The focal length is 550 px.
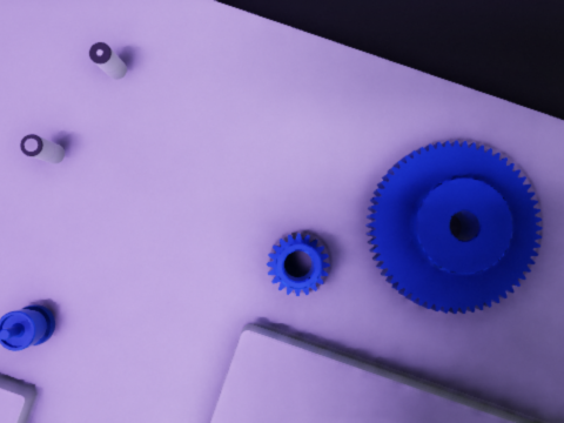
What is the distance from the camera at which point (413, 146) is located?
206 mm

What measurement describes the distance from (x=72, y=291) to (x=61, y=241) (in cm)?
1.9

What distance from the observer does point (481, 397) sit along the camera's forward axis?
0.200 meters

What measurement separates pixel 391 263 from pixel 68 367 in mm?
125

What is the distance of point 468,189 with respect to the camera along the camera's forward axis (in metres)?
0.185

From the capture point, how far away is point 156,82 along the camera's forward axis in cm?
20.9

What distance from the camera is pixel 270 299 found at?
0.204m

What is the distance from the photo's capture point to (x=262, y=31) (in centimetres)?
21.0

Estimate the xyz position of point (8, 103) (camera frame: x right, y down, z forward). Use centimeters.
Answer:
(-10.4, -4.1, 21.0)

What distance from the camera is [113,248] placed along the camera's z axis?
20.6 cm

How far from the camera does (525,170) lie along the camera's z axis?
20.5 centimetres

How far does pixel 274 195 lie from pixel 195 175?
0.031 meters

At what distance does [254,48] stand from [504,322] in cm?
14.0

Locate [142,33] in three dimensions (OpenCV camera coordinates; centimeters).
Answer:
(-5.3, -6.8, 21.0)

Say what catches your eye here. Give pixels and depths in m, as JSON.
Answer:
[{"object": "small blue cylinder", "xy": [8, 327], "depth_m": 0.191}]
